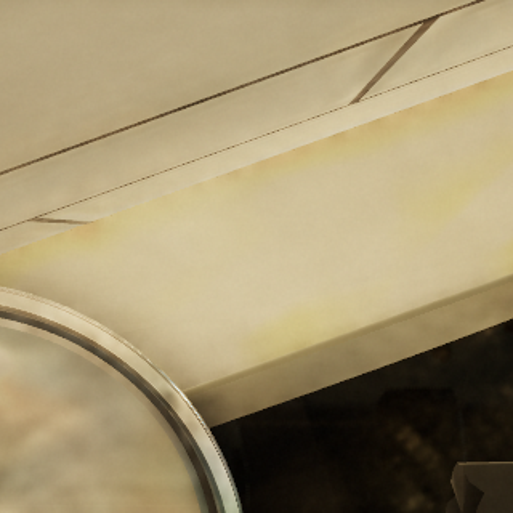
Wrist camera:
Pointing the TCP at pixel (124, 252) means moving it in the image up.
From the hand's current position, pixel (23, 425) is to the left.
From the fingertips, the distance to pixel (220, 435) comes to 0.021 m.
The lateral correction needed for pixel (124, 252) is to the left.
